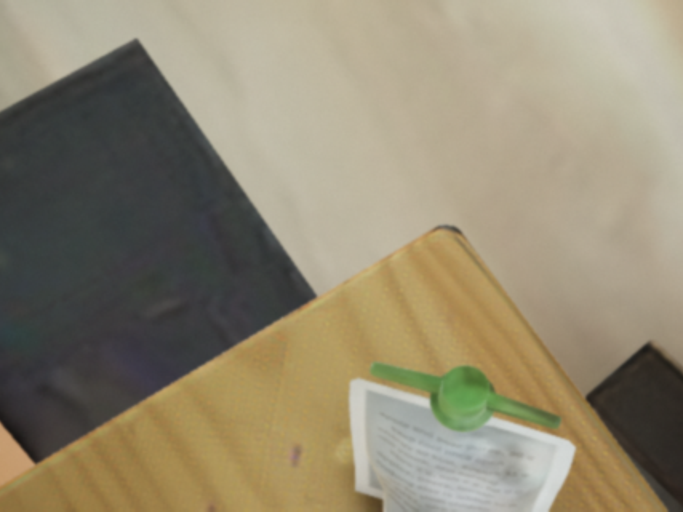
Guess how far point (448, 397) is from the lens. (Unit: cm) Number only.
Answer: 79
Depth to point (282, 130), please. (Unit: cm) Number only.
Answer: 203
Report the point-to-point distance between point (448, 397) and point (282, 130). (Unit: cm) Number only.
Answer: 125
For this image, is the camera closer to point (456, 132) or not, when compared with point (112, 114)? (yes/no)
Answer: No.
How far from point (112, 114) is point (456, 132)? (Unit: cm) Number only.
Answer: 51
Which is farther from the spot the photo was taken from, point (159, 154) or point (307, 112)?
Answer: point (307, 112)
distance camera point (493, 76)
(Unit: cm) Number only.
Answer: 205
